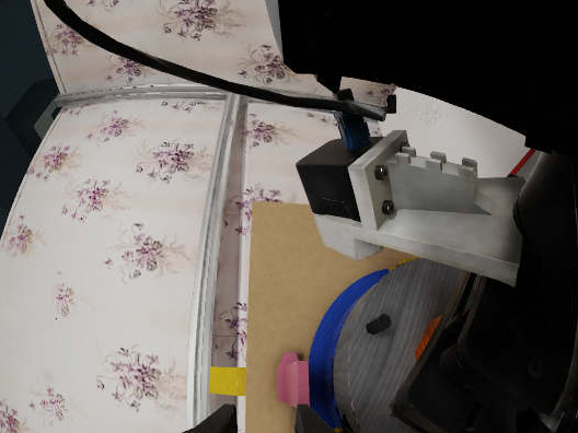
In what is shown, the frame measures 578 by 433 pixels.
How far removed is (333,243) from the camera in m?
0.12

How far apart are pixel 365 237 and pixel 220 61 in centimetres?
63.5

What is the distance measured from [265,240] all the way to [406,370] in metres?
0.14

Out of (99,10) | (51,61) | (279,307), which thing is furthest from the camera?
(51,61)

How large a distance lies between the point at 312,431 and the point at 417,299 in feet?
0.39

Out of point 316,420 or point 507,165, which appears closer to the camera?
point 316,420

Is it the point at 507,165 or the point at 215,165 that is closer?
the point at 507,165

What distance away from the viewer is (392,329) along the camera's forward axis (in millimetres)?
137

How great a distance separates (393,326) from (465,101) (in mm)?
153

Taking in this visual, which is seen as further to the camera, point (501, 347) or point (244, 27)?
point (244, 27)

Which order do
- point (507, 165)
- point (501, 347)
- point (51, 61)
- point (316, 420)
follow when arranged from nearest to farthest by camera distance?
point (501, 347) < point (316, 420) < point (507, 165) < point (51, 61)

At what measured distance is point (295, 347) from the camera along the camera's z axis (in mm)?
163

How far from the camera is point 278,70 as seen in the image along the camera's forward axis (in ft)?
1.94

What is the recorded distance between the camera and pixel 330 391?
137 mm

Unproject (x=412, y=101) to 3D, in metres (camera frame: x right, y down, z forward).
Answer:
(0.264, -0.248, 0.482)

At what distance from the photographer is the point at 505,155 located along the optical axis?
262mm

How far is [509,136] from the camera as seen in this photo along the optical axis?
9.90 inches

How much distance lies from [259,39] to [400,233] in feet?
2.01

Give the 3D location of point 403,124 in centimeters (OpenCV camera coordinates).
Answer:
(25.4, -20.6, 52.0)

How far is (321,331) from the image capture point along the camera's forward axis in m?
0.17

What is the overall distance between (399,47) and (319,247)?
201 millimetres

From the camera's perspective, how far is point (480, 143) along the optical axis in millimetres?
308

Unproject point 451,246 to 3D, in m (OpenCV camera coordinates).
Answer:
(0.048, 0.008, 0.066)
